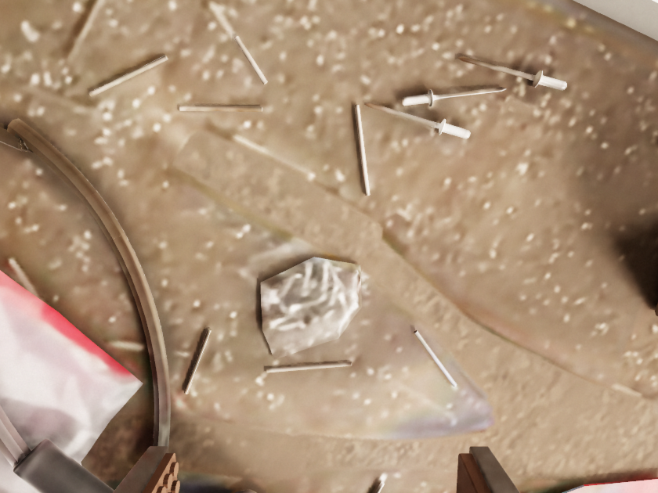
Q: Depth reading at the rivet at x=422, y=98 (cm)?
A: 16.4 centimetres
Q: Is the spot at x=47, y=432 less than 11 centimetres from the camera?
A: no
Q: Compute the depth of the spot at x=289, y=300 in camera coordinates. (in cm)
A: 18.0 centimetres
